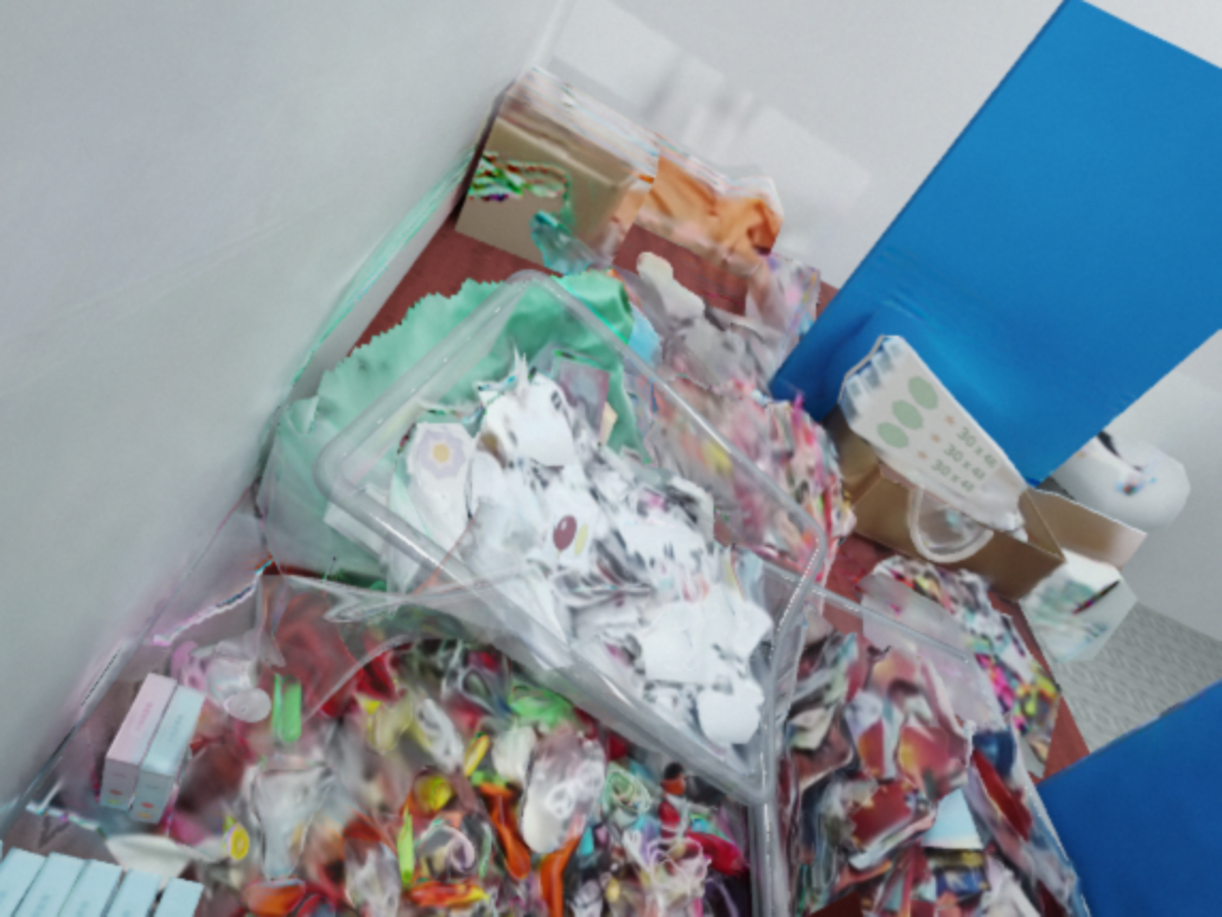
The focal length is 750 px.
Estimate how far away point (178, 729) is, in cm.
52.7
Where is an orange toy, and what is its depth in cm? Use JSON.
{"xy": [274, 905], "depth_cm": 52.8}
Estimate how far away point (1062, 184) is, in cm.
118.1
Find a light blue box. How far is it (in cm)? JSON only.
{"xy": [178, 903], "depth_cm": 45.1}
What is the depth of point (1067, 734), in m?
1.109
